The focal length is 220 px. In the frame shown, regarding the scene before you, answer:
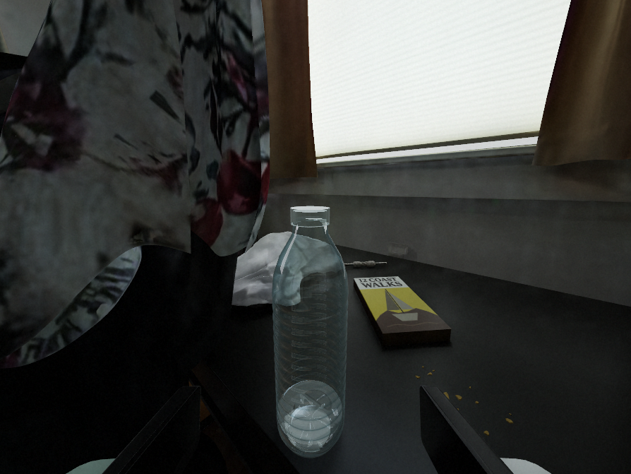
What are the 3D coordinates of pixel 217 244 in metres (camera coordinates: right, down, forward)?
(-0.086, 0.004, 0.190)

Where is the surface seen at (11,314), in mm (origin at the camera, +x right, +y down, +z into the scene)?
(-124, 31, 92)

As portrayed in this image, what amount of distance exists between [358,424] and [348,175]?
0.99m

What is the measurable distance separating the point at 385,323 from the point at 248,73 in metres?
0.33

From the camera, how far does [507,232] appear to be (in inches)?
31.04

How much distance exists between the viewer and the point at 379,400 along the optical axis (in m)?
0.23

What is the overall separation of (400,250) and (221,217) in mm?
954

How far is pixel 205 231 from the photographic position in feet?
0.66

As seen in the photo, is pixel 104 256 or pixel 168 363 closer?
pixel 104 256

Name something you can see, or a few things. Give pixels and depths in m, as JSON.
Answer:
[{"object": "yellow book", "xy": [399, 305], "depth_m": 0.370}, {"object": "white floral cloth", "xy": [99, 95], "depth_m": 0.106}, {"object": "plastic water bottle", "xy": [313, 335], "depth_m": 0.152}]

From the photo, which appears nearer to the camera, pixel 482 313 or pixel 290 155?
pixel 482 313

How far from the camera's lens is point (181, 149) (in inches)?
5.19

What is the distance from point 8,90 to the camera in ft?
0.70

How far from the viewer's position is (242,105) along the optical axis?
143 millimetres

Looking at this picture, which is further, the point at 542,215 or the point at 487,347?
the point at 542,215

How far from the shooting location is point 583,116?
0.49 m

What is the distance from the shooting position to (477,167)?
74.1 centimetres

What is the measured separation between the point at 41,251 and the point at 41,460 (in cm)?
40.0
